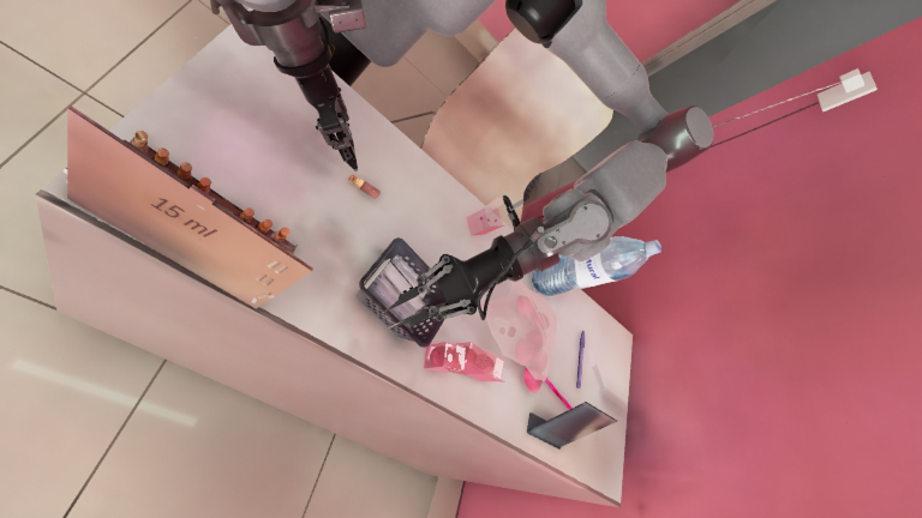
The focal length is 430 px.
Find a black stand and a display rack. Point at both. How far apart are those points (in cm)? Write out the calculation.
Black stand: pixel (573, 422), depth ~ 86.1 cm
Display rack: pixel (103, 168), depth ~ 42.4 cm
Offset in the image plane ~ 71.5 cm
Depth offset = 86.1 - 42.4 = 43.7 cm
Total distance = sqrt(offset in the image plane**2 + depth offset**2) = sqrt(71.5**2 + 43.7**2) = 83.8 cm
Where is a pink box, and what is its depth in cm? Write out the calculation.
Position in the image: (450, 359)
Edges: (425, 355), (464, 359)
Span in pixels = sqrt((464 - 425)**2 + (359 - 355)**2) = 39 px
Physical span ~ 7.2 cm
Depth = focal length * physical span / span in pixels = 430 * 7.2 / 39 = 79.4 cm
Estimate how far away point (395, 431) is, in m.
1.05
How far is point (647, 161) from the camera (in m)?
0.69
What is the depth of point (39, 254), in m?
1.04
